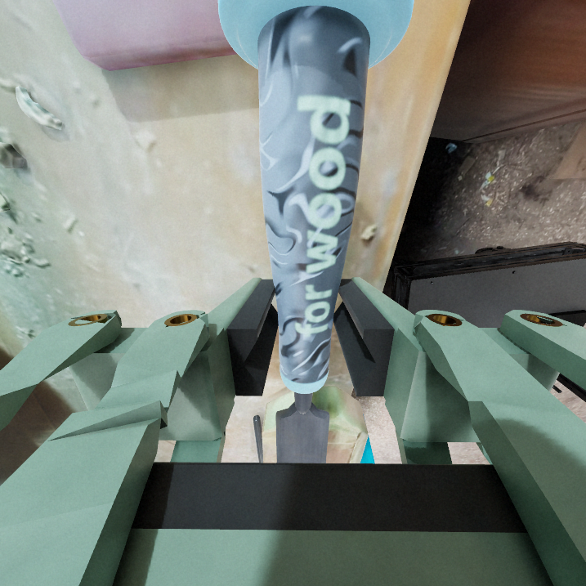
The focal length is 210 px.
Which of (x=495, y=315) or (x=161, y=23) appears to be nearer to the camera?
(x=161, y=23)

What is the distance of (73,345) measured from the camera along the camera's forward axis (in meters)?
0.038

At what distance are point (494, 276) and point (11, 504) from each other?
0.839m

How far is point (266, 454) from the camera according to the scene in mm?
201

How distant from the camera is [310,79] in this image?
0.054 meters

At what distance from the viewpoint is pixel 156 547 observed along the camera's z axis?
1.6 centimetres

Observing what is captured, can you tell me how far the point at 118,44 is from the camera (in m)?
0.093

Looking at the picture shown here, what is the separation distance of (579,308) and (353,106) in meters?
1.061

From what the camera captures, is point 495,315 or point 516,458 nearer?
point 516,458

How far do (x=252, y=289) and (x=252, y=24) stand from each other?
7.1 cm

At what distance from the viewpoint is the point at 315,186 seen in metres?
0.063

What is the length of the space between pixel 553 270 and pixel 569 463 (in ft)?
3.011

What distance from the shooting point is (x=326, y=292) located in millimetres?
80

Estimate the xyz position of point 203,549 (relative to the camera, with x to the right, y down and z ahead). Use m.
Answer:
(-0.007, 0.020, 0.016)

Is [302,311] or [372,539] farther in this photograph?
[302,311]

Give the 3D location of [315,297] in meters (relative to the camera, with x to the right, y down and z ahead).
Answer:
(0.009, 0.003, 0.080)

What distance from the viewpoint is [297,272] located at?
75 millimetres

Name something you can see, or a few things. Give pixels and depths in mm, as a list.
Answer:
- wood chisel (307, 143): 59 mm
- bent chip (42, 117): 112 mm
- grey chip (6, 161): 120 mm
